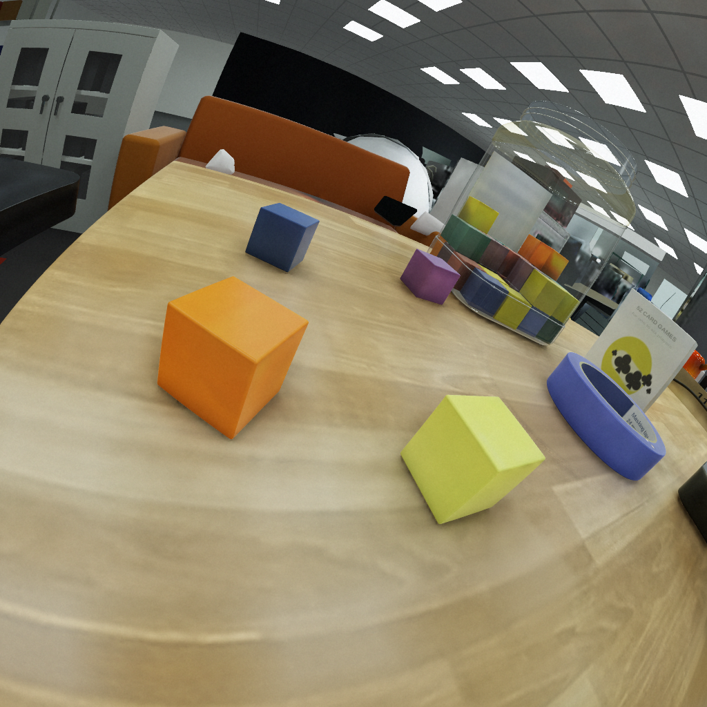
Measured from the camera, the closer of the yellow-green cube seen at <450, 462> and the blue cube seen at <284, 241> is the yellow-green cube.
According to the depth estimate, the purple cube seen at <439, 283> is 22.5 cm from the camera.
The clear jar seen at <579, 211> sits 21.4 cm from the camera.
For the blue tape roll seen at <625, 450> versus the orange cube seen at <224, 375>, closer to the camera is the orange cube.
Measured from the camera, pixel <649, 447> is 14.8 cm away.
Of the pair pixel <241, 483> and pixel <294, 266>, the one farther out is pixel <294, 266>.
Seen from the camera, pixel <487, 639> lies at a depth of 6.0 cm.
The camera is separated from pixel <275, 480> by 7.7 cm.
